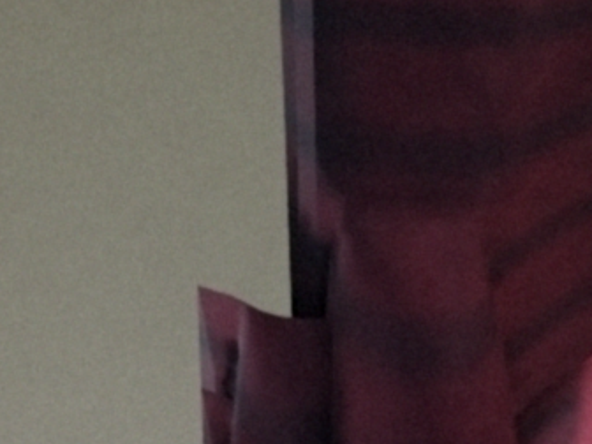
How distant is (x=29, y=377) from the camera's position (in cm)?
31.1

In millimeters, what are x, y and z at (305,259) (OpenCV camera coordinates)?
(1, 3, 93)

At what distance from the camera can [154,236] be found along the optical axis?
1.060 feet

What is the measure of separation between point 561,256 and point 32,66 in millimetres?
220

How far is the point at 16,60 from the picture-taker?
11.71 inches

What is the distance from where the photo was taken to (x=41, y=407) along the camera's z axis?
31.4 cm

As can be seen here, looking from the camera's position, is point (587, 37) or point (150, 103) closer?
point (587, 37)

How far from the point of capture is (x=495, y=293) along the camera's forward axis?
3.64 inches

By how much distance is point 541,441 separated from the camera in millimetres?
108

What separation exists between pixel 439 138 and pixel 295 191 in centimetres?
1.2

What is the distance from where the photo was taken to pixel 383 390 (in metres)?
0.08

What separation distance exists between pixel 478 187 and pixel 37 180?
22.5 cm

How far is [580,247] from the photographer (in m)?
0.10

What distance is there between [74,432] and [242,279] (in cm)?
5.7

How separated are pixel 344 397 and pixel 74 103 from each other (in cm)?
23.4

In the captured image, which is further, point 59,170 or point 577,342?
point 59,170

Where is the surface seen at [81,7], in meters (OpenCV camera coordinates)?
(-0.050, -0.050, 0.304)

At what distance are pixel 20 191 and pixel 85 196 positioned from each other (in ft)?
0.05

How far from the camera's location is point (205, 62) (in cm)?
32.3

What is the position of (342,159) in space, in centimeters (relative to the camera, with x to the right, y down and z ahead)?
(0.3, -0.4, 9.2)
